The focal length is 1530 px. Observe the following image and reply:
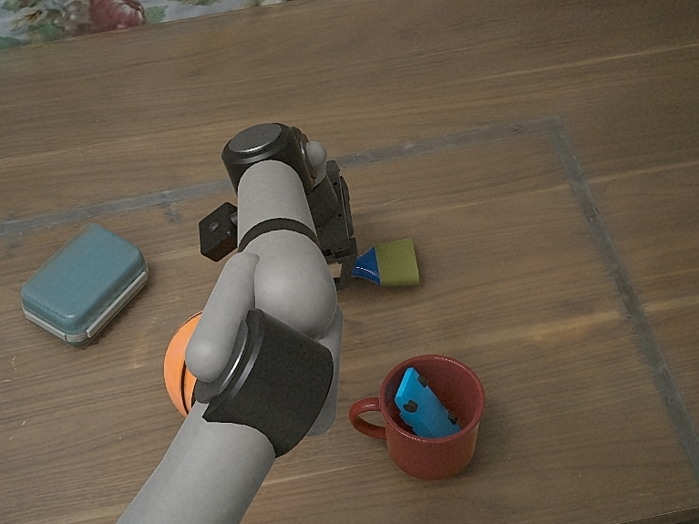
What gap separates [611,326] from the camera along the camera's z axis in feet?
4.877

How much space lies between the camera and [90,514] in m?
1.373

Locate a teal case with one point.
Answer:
(60,292)

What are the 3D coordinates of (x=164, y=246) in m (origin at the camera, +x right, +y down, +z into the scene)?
(-0.189, -0.016, 1.565)

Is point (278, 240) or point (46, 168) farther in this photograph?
point (46, 168)

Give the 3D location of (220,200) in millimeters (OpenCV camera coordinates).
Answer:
(-135, -64, 1602)

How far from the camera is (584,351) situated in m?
1.469

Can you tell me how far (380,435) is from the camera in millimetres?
1388

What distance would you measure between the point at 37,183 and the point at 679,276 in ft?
2.211

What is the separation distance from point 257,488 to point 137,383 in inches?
17.53

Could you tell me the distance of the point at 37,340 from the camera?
149.6 cm

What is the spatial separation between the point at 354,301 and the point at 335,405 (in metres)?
0.453

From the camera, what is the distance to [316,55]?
1735 millimetres

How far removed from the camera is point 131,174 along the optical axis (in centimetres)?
162.9

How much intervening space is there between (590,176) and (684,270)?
5.97 inches

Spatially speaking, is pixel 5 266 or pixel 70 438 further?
pixel 5 266

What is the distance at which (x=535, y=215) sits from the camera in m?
1.577

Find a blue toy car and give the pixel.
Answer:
[413,395]

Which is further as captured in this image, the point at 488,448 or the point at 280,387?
the point at 488,448
